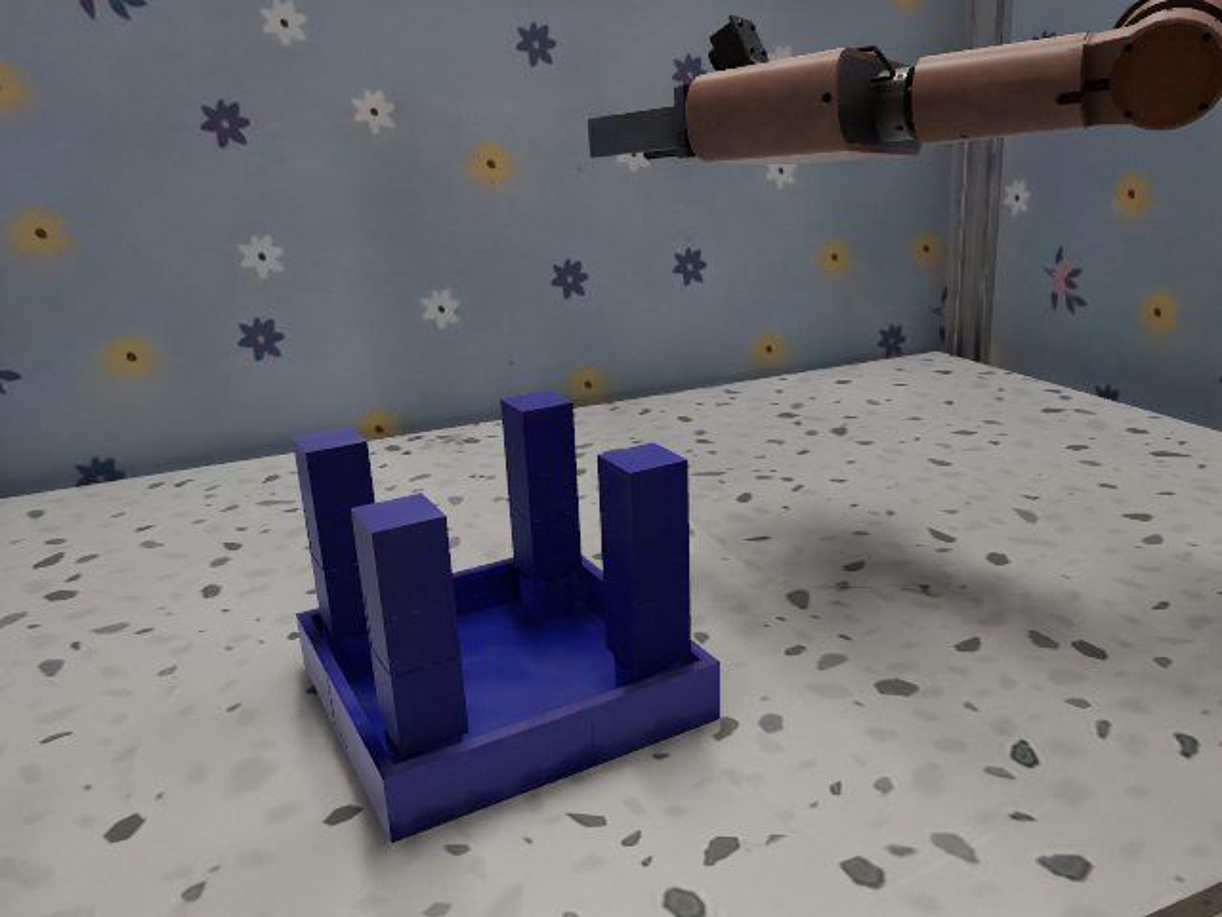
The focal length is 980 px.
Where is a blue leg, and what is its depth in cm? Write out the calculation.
Location: (392, 581)
Edge pixels: (396, 498), (430, 744)
Apparent size = sqrt((430 - 396)**2 + (744 - 498)**2) = 248 px
Real size ~ 10.4 cm
Depth = focal length * real size / apparent size = 980 * 10.4 / 248 = 41.1 cm
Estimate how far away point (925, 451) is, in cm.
81.7
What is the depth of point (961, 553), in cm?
63.2
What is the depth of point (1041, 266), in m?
1.046
